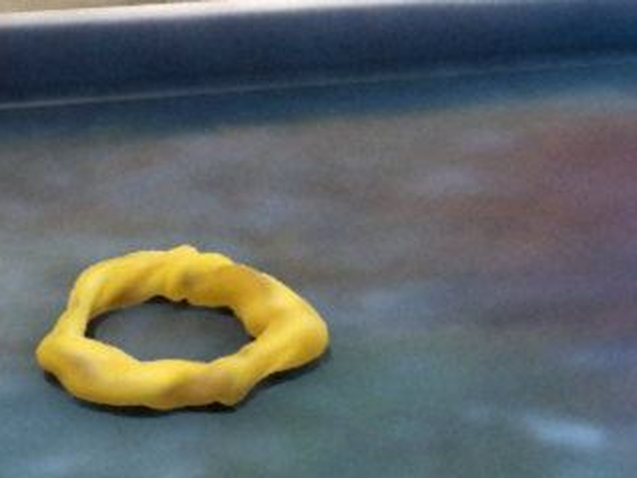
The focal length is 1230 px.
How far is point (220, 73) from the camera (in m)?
0.411
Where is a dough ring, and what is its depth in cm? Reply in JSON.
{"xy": [292, 346], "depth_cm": 27.5}
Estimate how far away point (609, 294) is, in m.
0.307
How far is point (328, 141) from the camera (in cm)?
38.0
